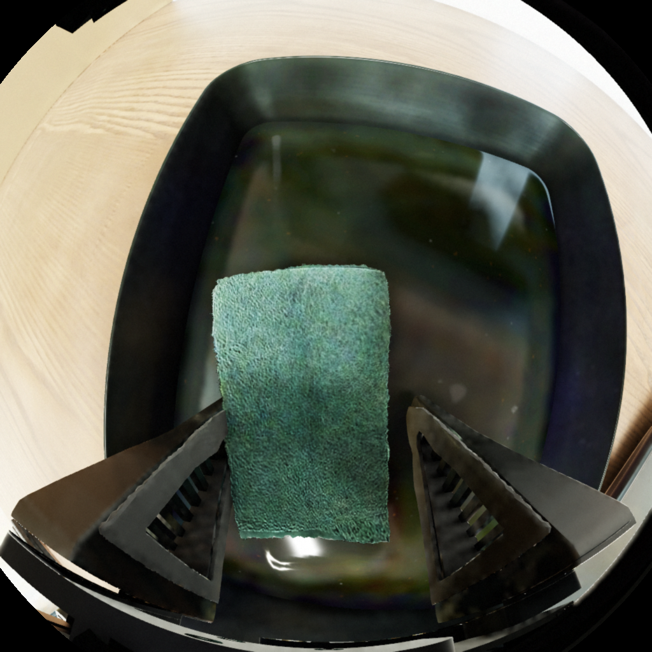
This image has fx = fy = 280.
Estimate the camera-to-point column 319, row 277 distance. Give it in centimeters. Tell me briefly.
The camera is separated from point column 319, row 277 by 8.5 centimeters.

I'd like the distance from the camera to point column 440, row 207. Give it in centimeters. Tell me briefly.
From where the picture was taken, point column 440, row 207 is about 10.9 centimeters away.

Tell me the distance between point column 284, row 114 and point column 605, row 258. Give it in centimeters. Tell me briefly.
The estimated distance from point column 605, row 258 to point column 284, row 114 is 16.7 centimeters.

